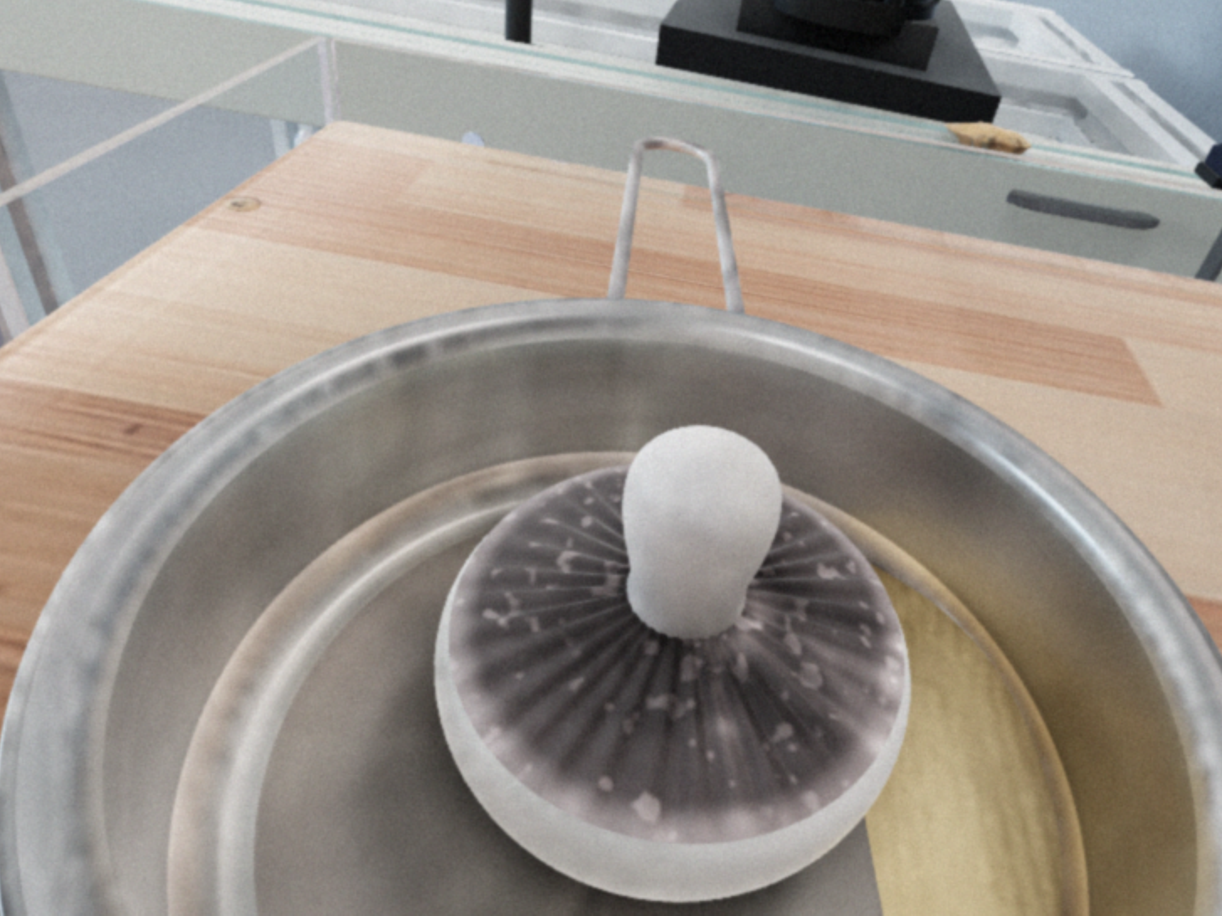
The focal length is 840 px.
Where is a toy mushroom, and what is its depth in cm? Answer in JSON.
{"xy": [644, 594], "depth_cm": 7.3}
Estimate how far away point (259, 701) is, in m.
0.09
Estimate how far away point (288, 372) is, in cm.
8.9
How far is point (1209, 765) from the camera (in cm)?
7.0
